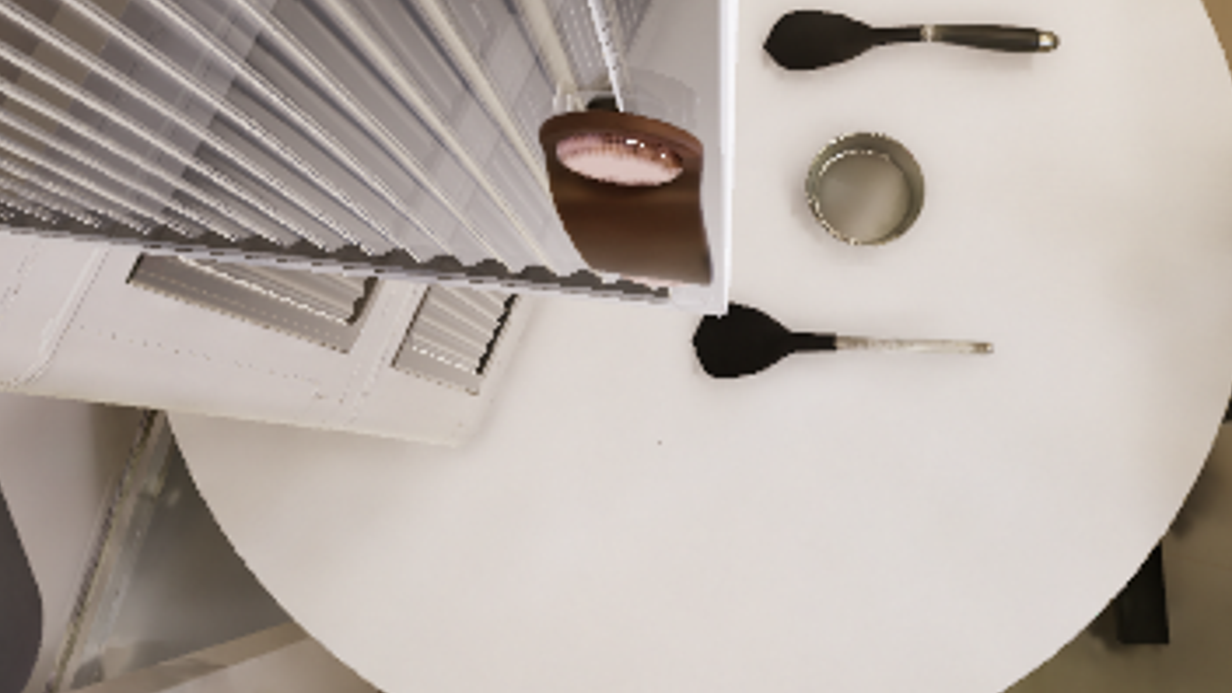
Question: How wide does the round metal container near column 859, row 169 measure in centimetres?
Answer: It measures about 9.5cm.

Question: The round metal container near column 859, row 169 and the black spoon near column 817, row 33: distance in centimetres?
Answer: It comes to 12.0cm.

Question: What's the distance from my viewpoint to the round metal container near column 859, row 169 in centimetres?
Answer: The camera is 87.7cm from the round metal container near column 859, row 169.

